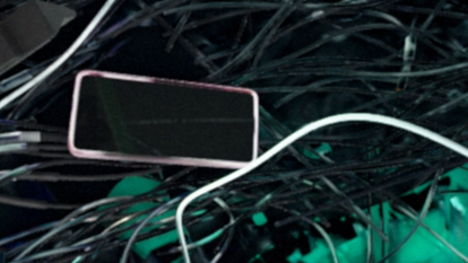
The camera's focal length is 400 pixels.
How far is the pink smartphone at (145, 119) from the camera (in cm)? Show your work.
Physical size ≈ 16.3 cm
Edges: (72, 112), (257, 130)
Apparent size = √((257 − 72)² + (130 − 112)²) = 186 px
Distance from the camera = focal length × physical size ÷ apparent size = 400 × 16.3 ÷ 186 = 35.1 cm
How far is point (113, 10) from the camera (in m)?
0.375
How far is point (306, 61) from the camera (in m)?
0.413
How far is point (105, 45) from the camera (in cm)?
38.3
